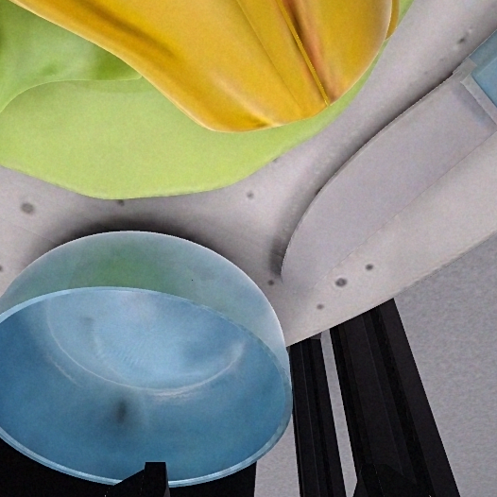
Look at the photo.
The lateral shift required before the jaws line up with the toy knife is 41 millimetres right.
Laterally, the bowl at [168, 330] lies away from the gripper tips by 23 millimetres left.
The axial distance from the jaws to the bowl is 40 millimetres.
